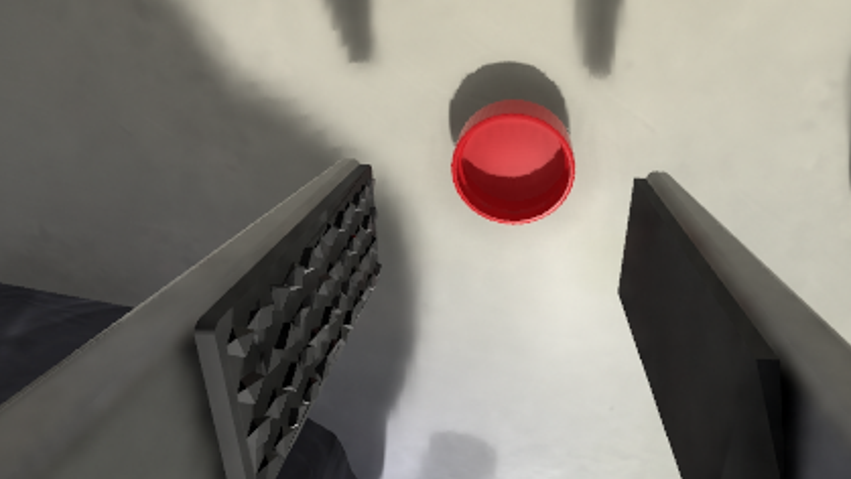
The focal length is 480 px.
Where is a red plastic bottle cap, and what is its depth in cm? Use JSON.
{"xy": [514, 159], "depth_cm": 12.7}
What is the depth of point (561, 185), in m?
0.122
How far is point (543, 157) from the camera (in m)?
0.126
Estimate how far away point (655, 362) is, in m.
0.069
